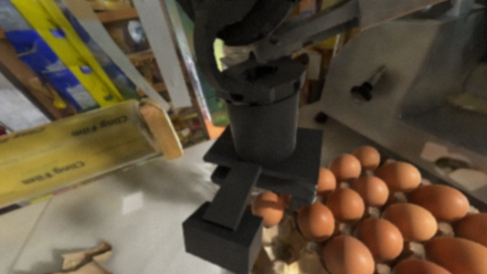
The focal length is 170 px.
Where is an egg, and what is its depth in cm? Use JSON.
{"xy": [405, 174], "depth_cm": 22.0}
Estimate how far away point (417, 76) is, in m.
0.253
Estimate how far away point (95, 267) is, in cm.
22.8
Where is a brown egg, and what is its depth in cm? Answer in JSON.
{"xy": [270, 207], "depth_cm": 21.5}
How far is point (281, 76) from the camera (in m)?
0.106
